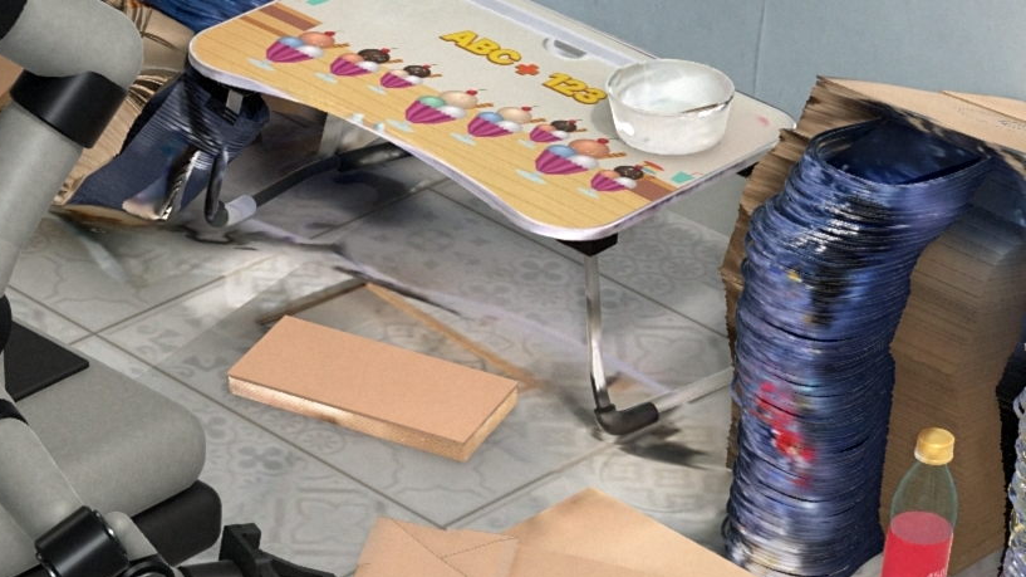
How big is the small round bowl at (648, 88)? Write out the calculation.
True span ≈ 12.1 cm
Edge pixels: (610, 106), (730, 106)
Apparent span = 730 − 610 = 120 px
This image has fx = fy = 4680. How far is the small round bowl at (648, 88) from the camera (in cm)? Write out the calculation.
Depth = focal length × true span / apparent span = 4680 × 12.1 / 120 = 471.9 cm
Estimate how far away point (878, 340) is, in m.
4.35
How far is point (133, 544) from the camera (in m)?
3.90
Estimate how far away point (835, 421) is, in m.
4.36
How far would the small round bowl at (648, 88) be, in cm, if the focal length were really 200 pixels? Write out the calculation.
Depth = focal length × true span / apparent span = 200 × 12.1 / 120 = 20.2 cm
